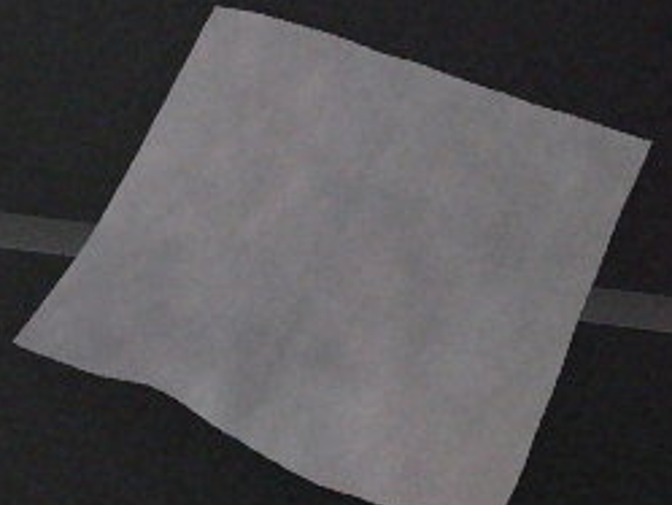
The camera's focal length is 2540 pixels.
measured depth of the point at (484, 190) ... 55.7cm
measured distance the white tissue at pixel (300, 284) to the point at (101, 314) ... 4.3cm
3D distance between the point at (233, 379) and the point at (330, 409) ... 2.1cm
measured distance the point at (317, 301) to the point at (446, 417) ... 4.0cm
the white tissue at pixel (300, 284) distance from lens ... 53.9cm
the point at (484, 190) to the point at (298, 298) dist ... 5.1cm
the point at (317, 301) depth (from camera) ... 53.7cm
